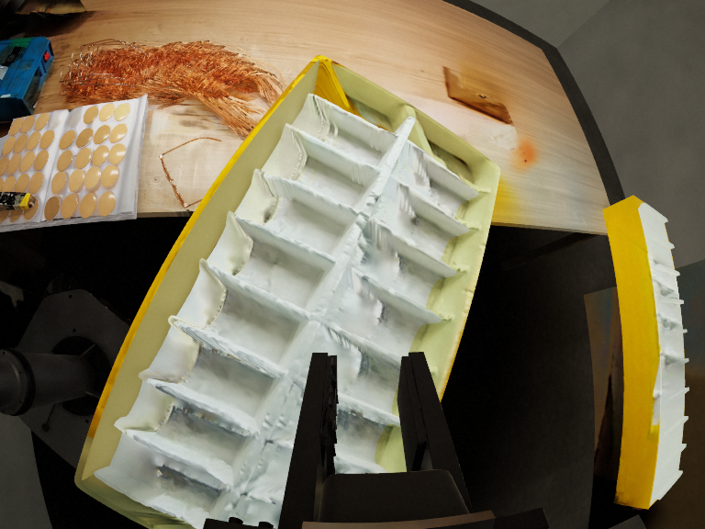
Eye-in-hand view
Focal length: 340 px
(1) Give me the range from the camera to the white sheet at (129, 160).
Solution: about 53.3cm
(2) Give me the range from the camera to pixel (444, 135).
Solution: about 54.1cm
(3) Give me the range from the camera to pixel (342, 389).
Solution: about 43.6cm
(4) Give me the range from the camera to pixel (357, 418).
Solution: about 43.3cm
